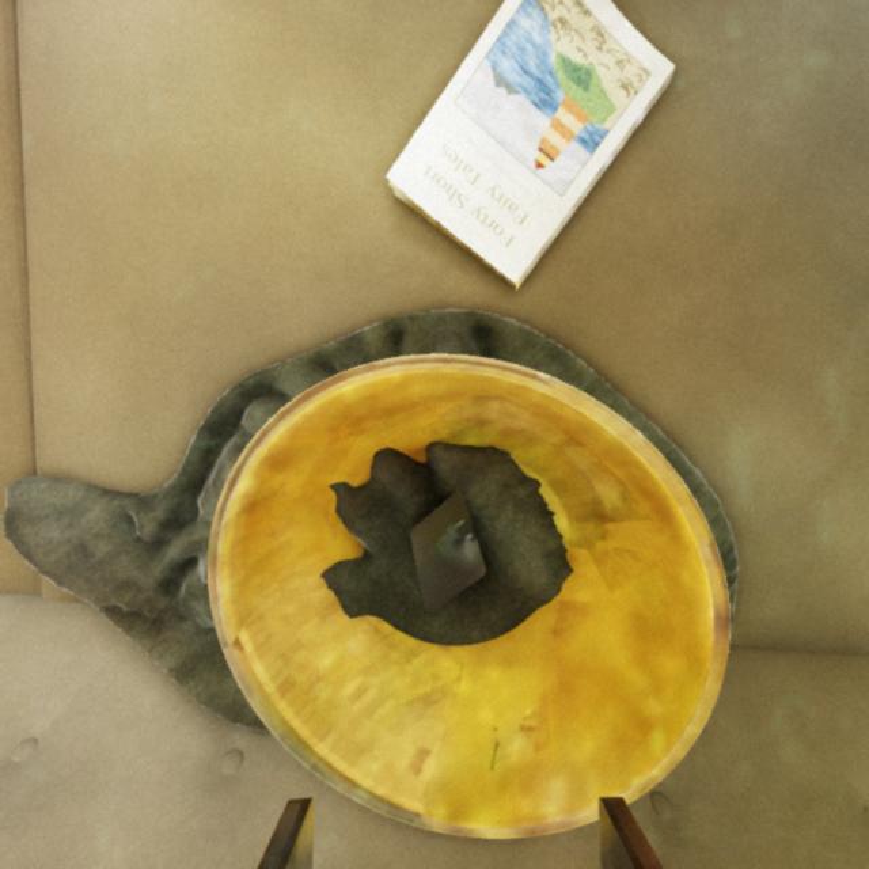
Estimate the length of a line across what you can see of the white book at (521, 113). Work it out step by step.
Actual size: about 12.9 cm
Opposite edges: (459, 67), (602, 173)
Apparent size = sqrt((602 - 459)^2 + (173 - 67)^2) = 178 px
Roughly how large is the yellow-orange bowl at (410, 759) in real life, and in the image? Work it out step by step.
Actual size: about 28.1 cm
Opposite edges: (229, 476), (709, 716)
Apparent size = sqrt((709 - 229)^2 + (716 - 476)^2) = 537 px
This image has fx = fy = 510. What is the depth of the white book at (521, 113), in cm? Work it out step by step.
Distance = focal length * actual size / apparent size = 510 * 12.9 / 178 = 37.0 cm
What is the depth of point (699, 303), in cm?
41.8
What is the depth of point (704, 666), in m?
0.255
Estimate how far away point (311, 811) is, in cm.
15.1
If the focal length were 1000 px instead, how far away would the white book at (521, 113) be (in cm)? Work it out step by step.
Distance = focal length * actual size / apparent size = 1000 * 12.9 / 178 = 72.5 cm
